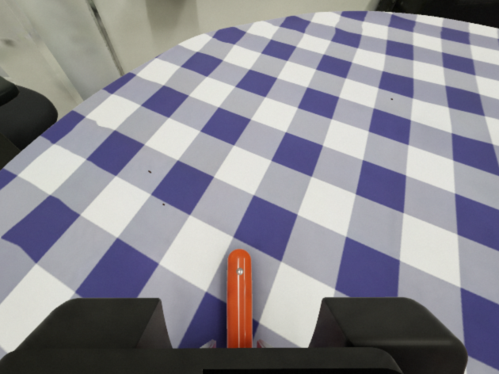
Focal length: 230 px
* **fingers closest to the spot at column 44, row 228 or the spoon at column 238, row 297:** The spoon at column 238, row 297.
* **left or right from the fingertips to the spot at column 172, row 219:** Left.
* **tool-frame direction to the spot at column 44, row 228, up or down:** Up.
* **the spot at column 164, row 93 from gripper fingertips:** 27 centimeters.
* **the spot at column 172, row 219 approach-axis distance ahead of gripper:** 7 centimeters.
